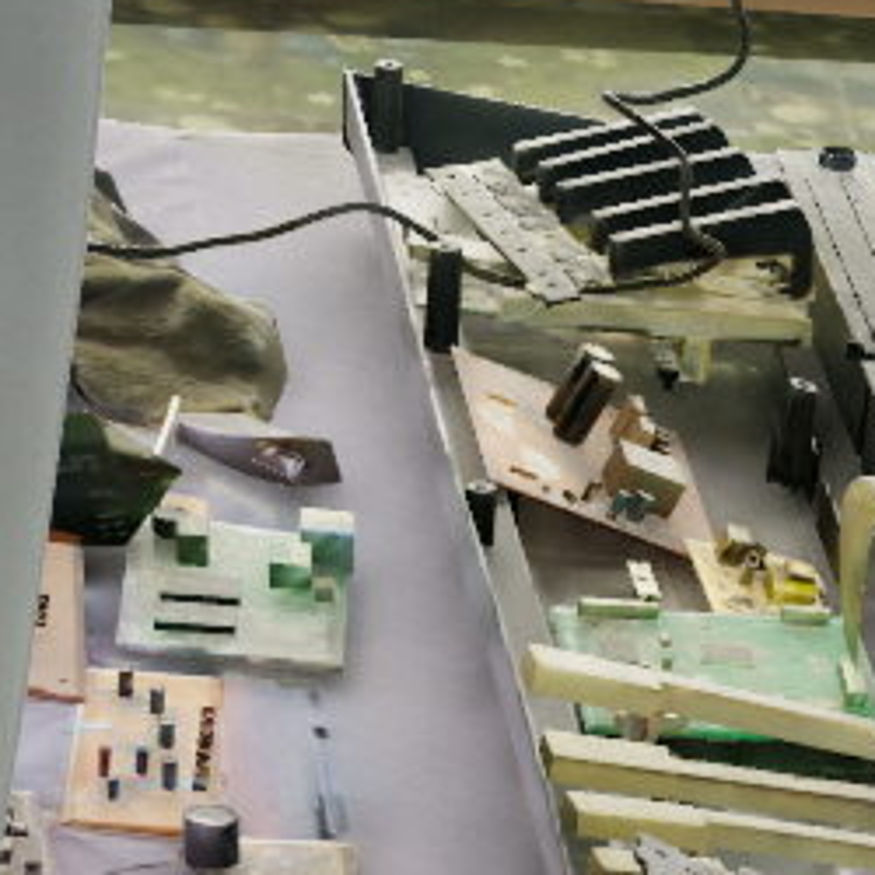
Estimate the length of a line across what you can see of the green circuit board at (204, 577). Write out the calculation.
True size ≈ 8.6 cm
Endpoints: (126, 570), (345, 592)
Size in the image = √((345 - 126)² + (592 - 570)²) = 220 px
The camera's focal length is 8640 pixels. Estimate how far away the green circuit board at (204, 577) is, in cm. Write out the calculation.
Depth = focal length · true size / size in the image = 8640 · 8.6 / 220 = 337.7 cm
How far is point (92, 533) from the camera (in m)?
3.40
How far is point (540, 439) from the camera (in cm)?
350.6
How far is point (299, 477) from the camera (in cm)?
348.1
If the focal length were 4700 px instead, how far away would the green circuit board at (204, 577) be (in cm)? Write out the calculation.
Depth = focal length · true size / size in the image = 4700 · 8.6 / 220 = 183.7 cm
